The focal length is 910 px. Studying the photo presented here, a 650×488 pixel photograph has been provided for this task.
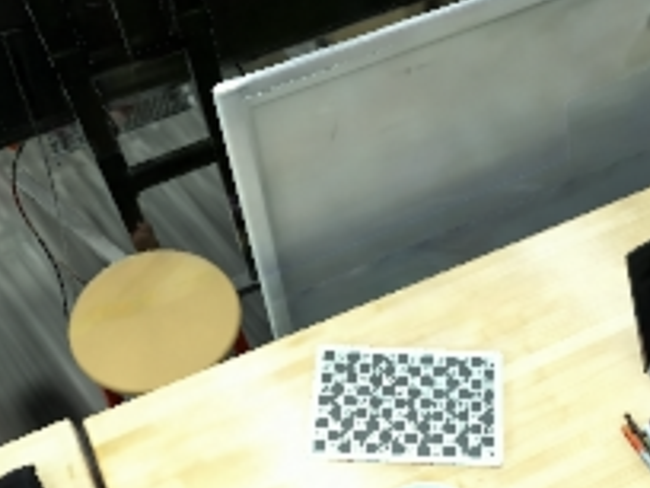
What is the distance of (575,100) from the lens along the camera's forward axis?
5.362 feet

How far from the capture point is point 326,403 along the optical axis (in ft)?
4.68

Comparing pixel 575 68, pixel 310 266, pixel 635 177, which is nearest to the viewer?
pixel 575 68

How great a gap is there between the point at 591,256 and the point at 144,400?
787mm

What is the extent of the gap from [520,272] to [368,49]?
18.80 inches

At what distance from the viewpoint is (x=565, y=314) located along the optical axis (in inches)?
58.95

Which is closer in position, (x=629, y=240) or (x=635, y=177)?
(x=629, y=240)

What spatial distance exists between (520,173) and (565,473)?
631 mm

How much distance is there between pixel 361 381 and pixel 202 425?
0.26 meters

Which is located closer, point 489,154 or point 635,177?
point 489,154

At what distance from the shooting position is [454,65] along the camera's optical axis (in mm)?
1432

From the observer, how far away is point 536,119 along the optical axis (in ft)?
5.34

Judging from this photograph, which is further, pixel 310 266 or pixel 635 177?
pixel 635 177

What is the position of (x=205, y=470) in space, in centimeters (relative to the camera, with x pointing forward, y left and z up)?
(138.2, 17.8, -34.3)

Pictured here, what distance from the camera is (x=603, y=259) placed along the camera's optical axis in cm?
155.8

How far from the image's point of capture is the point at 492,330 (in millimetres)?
1490

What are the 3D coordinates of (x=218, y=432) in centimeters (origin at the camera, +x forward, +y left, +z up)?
(142.0, 16.2, -29.2)

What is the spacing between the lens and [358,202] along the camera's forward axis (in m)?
1.59

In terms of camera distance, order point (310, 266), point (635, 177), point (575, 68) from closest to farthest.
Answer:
1. point (575, 68)
2. point (310, 266)
3. point (635, 177)

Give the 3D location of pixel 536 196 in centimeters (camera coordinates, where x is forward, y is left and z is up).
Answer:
(182.1, -42.8, 9.6)

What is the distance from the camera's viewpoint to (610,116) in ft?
5.64

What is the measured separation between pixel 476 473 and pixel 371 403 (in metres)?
0.20

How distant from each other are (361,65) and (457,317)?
0.44 metres
